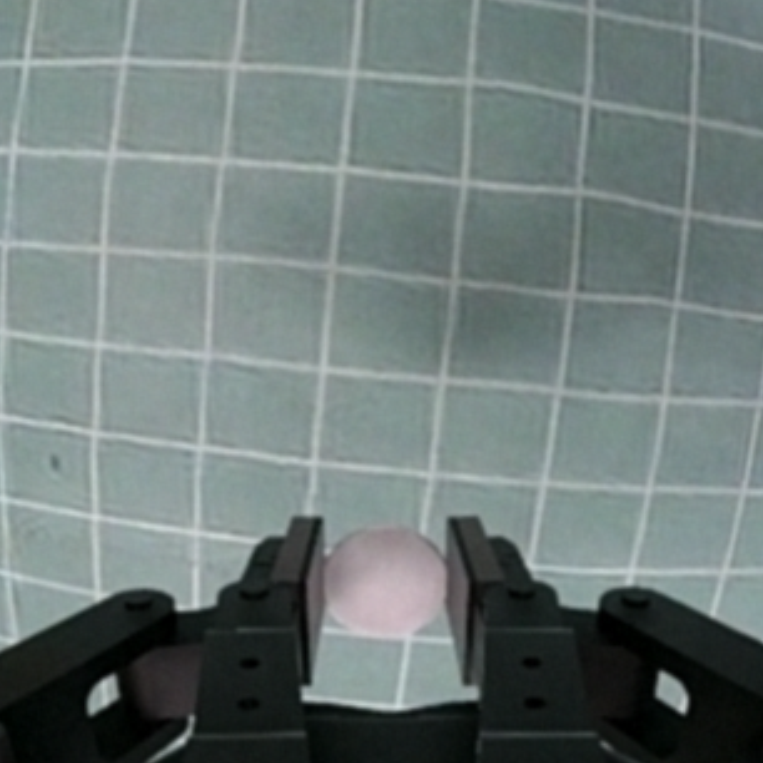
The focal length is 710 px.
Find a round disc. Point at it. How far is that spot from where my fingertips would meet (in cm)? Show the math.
Where the fingertips would meet: pixel (385, 569), depth ≈ 14.9 cm
Round disc: pixel (407, 577), depth ≈ 15.1 cm
Forward = object depth - fingertip depth = 15.1 - 14.9 = 0.2 cm
Right of the fingertips ≈ 0.5 cm
Down from the fingertips ≈ 0.2 cm
Total distance = sqrt(forward^2 + right^2 + down^2) = sqrt(0.2^2 + 0.5^2 + 0.2^2) = 0.6 cm
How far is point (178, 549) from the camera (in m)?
0.292
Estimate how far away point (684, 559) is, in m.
0.288
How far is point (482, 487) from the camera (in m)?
0.286
